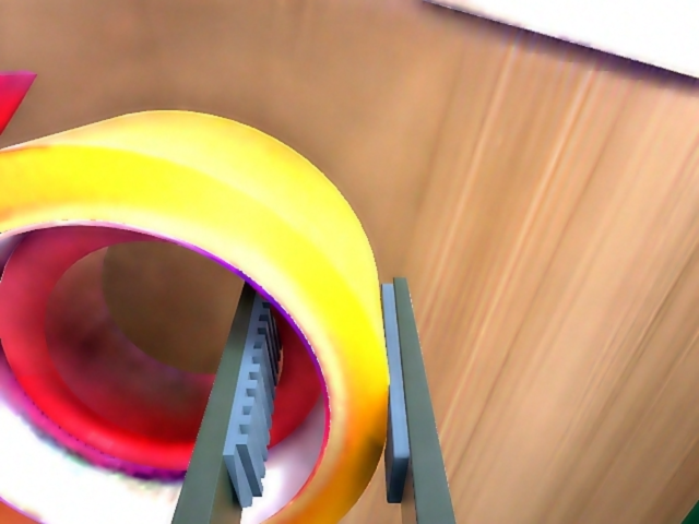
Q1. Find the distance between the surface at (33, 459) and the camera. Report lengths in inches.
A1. 4.8in, roughly.

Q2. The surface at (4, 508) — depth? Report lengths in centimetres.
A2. It's roughly 11.3cm from the lens.

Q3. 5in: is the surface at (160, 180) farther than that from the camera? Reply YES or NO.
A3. NO

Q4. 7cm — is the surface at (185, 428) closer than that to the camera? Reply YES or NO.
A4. NO

